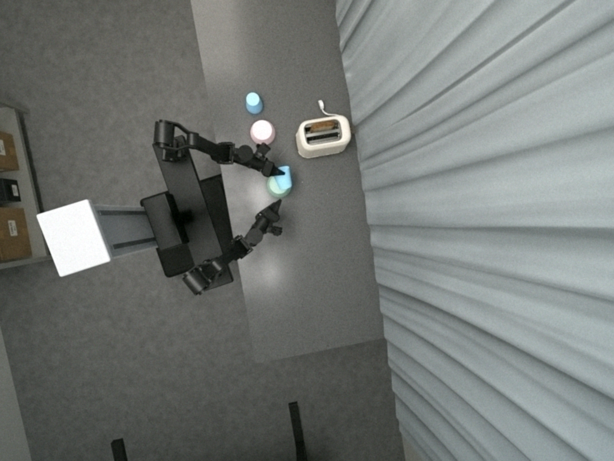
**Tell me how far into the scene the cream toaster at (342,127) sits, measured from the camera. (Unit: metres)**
Approximately 1.28 m

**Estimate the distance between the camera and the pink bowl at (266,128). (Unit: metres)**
Approximately 1.37 m

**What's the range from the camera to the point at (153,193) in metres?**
Approximately 2.16 m

